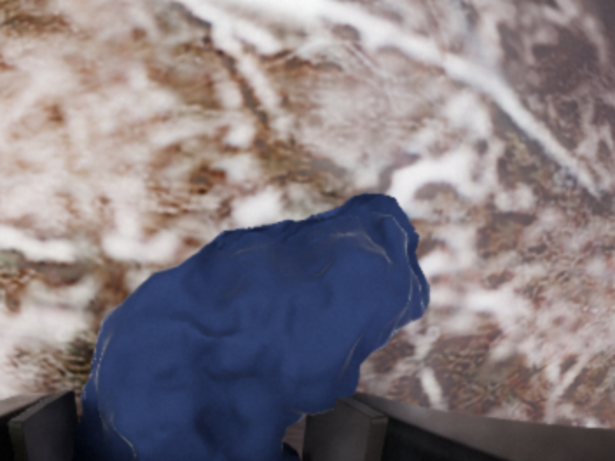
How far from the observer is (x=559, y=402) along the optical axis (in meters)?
0.144

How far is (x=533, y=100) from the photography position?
122mm

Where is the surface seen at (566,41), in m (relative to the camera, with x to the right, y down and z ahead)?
(0.072, -0.048, 0.122)

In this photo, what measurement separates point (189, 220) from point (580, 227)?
105mm

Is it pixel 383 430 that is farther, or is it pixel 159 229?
pixel 159 229

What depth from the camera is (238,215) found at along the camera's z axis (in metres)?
0.109

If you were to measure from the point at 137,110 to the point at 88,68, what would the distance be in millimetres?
14

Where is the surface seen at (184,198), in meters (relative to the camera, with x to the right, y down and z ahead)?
(-0.026, -0.007, 0.106)

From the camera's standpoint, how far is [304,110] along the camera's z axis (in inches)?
4.27

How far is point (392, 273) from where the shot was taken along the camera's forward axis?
0.269ft

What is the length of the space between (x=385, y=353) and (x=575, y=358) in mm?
66

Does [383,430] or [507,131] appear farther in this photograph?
[507,131]

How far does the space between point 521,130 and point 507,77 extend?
0.044ft

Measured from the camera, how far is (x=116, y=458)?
7.1 centimetres

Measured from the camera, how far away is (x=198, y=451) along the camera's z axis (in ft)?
0.236

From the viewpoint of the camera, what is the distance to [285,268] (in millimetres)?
83

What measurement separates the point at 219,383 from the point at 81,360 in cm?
5.0

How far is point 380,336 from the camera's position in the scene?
3.11 inches

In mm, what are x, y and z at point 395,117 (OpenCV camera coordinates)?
(20, -25, 114)

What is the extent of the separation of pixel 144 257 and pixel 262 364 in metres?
0.045
